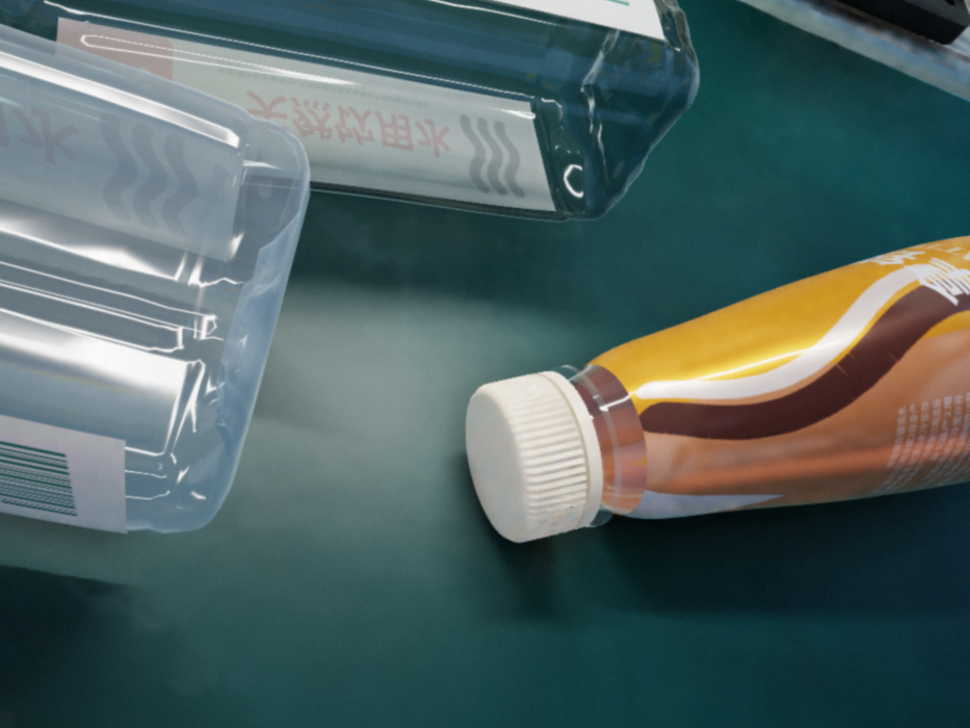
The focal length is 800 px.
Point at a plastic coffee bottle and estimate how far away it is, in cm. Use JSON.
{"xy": [705, 433], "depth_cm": 14.5}
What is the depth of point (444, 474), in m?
0.16
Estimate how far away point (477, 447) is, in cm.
15.5
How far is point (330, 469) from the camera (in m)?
0.15
